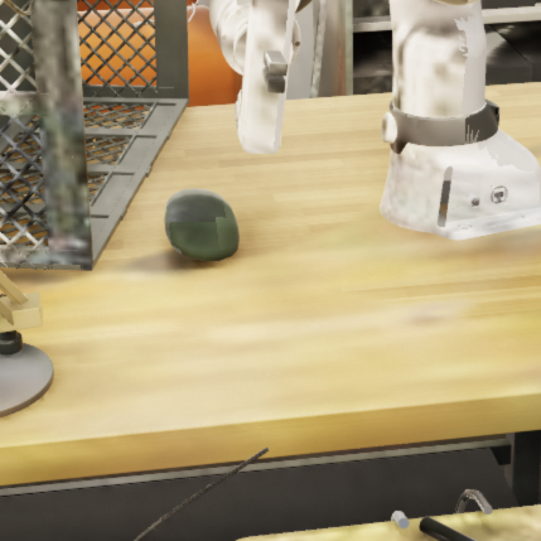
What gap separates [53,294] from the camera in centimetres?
148.9

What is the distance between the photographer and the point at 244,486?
85.16 inches

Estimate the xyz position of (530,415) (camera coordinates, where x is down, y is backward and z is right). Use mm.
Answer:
(137, -1285, 246)

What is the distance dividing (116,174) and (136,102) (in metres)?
0.282

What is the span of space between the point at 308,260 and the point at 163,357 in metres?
0.264

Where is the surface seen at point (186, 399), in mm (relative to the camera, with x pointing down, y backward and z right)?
(121, -1283, -80)

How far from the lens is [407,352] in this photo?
1.350m

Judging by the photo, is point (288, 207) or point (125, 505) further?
point (125, 505)

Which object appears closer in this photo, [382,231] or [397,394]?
[397,394]

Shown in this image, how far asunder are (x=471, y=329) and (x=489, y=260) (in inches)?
6.63

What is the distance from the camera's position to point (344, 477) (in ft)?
7.141

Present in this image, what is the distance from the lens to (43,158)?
58.26 inches

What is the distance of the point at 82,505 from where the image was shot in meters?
2.131

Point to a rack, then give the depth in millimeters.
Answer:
(37, 72), 1435 millimeters

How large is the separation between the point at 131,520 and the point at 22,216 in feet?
2.036

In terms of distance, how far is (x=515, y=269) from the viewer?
4.958ft

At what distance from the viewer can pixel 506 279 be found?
1.489 meters

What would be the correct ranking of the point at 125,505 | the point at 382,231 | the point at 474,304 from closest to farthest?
the point at 474,304, the point at 382,231, the point at 125,505
